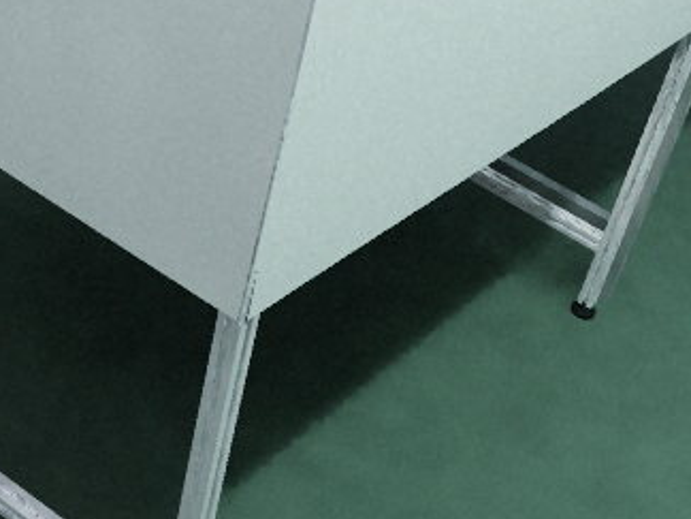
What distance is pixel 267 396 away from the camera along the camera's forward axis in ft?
7.262

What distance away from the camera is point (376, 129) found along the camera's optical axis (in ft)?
4.365

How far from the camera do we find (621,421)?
7.687ft

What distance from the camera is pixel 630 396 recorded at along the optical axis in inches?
94.73

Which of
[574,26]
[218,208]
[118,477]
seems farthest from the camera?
[118,477]

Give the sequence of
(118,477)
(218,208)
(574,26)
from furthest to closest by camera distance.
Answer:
(118,477) > (574,26) > (218,208)

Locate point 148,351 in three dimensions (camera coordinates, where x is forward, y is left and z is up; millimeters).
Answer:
(2243, 323, -152)

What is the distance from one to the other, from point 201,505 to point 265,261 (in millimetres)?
338

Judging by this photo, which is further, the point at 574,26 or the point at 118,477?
the point at 118,477

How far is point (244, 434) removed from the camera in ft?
6.994

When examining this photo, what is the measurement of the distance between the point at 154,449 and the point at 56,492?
168mm

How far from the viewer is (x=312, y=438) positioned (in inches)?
84.81

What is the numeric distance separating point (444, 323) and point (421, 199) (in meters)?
0.953

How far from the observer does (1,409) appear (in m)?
2.075

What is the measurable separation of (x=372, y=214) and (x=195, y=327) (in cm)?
93.4

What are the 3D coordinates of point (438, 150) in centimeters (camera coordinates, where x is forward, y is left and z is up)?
(149.6, -10.5, 12.2)

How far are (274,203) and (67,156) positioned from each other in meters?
0.256

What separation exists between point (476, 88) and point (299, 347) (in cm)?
93.3

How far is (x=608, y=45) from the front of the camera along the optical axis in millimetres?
1806

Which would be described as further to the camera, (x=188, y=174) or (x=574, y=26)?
(x=574, y=26)

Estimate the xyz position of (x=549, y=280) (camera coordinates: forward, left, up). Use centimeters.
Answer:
(264.7, -40.8, -4.3)

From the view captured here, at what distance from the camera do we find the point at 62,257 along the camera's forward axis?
7.852 feet
